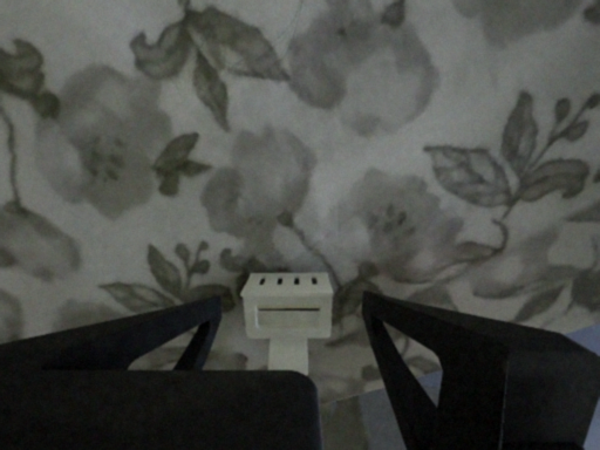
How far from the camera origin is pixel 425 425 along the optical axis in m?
0.070

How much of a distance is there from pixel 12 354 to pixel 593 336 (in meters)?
1.515

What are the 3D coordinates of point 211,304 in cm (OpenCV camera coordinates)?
(-4.5, 4.0, 10.4)

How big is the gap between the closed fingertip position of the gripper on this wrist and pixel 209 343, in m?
0.045

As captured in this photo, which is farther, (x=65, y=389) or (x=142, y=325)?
(x=142, y=325)

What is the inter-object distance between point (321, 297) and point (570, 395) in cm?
8.2

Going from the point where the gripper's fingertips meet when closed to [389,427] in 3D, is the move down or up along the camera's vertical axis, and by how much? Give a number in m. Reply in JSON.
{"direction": "down", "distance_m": 0.227}

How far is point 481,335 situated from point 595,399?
0.023 meters

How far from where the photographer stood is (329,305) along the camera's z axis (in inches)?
4.43

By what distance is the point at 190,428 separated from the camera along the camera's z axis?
0.030m

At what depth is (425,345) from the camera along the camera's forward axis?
0.061 m

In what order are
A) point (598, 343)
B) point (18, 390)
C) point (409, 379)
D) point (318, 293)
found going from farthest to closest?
point (598, 343) > point (318, 293) > point (409, 379) > point (18, 390)

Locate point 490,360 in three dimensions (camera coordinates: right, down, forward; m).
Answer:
(0.038, 0.027, 0.041)

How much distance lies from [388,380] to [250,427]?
3.07 inches

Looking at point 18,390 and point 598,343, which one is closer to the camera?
point 18,390

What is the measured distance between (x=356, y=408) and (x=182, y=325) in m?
0.331

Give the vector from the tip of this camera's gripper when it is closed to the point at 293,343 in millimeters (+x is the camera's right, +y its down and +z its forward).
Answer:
(1, 23, 0)

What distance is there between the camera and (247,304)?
0.112 meters

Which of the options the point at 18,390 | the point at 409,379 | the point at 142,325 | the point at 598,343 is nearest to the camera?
the point at 18,390

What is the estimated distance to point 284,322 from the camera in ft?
0.418

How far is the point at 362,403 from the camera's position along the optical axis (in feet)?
0.970

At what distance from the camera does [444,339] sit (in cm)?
5.3

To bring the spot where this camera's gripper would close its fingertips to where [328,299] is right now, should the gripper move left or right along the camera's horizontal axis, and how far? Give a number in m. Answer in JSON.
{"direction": "right", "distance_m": 0.020}

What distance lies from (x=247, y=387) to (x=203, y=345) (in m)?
0.076

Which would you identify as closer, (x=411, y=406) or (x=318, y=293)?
(x=411, y=406)

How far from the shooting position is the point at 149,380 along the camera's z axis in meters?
0.036

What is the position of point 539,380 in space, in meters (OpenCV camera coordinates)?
(0.046, 0.030, 0.039)
